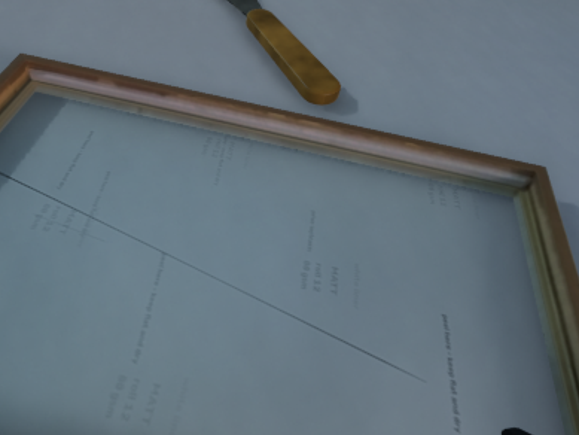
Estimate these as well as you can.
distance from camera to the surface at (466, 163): 12 inches
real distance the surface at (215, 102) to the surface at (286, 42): 4 inches
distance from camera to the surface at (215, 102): 11 inches
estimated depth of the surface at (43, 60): 11 inches
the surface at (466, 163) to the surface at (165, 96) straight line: 7 inches
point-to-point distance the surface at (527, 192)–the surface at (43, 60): 12 inches
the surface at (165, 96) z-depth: 11 inches
